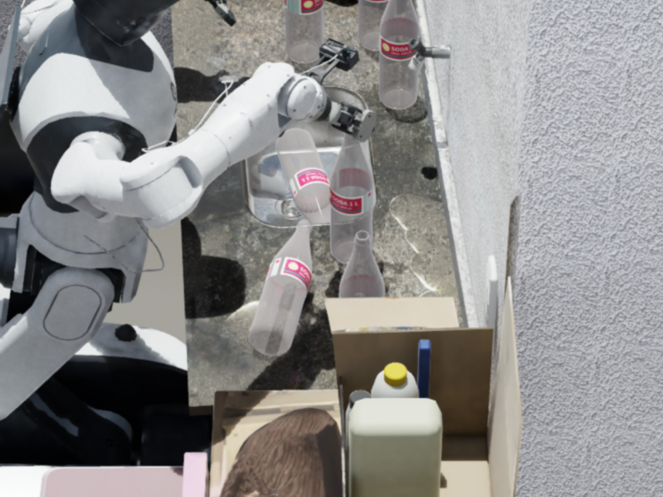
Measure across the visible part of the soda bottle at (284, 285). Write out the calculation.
Physical size ≈ 8.4 cm
Opposite edges: (265, 280), (307, 293)
Size in the image = √((307 - 265)² + (293 - 280)²) = 44 px
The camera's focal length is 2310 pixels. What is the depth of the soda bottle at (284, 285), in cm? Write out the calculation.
Distance from the camera = focal length · physical size / size in the image = 2310 · 8.4 / 44 = 441.0 cm
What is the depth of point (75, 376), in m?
4.983
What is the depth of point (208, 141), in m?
3.871
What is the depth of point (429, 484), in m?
3.769
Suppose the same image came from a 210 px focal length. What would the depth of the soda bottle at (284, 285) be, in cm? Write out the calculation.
Distance from the camera = focal length · physical size / size in the image = 210 · 8.4 / 44 = 40.1 cm
